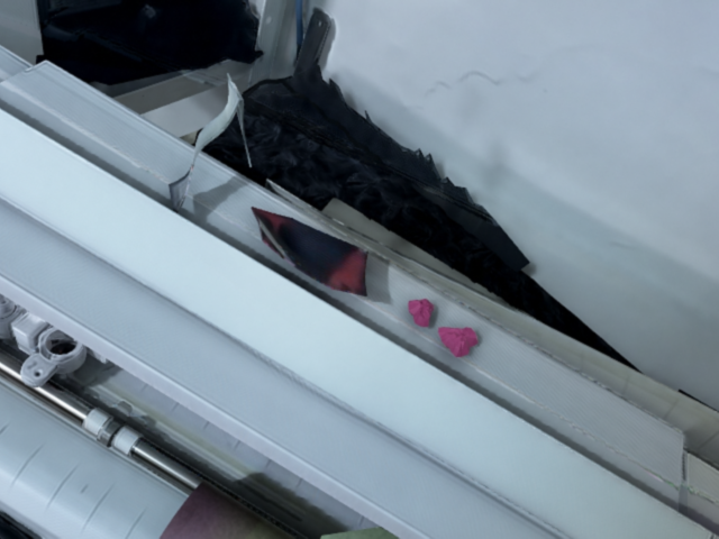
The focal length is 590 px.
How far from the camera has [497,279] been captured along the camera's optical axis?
21.97 inches

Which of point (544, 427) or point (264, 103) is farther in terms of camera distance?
point (264, 103)

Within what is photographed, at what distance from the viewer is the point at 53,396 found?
12.58 inches

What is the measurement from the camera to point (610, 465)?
0.29 meters

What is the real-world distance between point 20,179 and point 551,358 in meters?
0.28

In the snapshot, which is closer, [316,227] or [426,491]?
[426,491]

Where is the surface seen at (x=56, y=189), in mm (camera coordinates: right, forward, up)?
(-141, 277, 37)

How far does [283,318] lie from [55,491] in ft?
0.51

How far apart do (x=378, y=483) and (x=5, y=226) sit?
0.20m

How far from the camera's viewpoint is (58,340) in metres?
0.33

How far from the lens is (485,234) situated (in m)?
0.58

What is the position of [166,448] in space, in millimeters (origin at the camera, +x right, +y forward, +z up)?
(-107, 330, -100)

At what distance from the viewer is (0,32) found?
0.41m

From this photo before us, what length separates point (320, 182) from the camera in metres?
0.55

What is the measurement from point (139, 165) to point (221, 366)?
4.97 inches

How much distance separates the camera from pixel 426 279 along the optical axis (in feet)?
1.07

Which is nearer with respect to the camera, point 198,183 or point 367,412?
point 367,412
